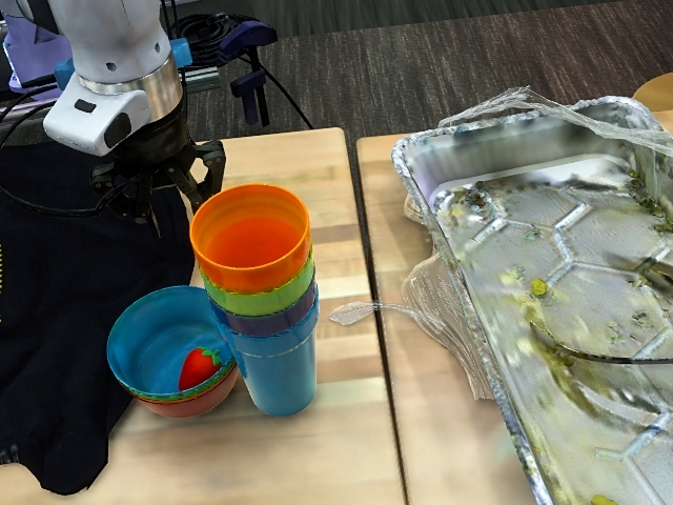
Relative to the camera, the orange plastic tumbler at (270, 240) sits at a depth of 600 mm.
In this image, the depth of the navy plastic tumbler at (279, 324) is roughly 557 mm.
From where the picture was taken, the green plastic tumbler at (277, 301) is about 537 mm away.
